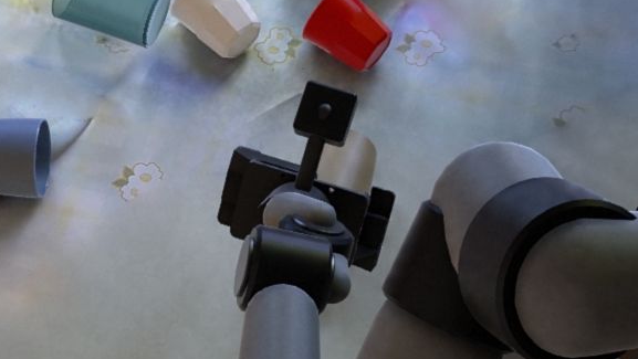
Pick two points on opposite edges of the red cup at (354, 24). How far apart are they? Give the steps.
Actual span ≈ 5.5 cm
Opposite edges: (328, 51), (370, 9)
Span in pixels = √((370 - 328)² + (51 - 9)²) = 59 px
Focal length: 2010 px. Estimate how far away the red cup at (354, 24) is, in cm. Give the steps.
Depth = focal length · actual span / span in pixels = 2010 · 5.5 / 59 = 187.4 cm
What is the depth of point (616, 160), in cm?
186.3
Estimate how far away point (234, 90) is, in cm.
186.8
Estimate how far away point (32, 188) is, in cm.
174.1
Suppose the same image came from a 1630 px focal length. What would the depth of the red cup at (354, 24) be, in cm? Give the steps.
Depth = focal length · actual span / span in pixels = 1630 · 5.5 / 59 = 151.9 cm
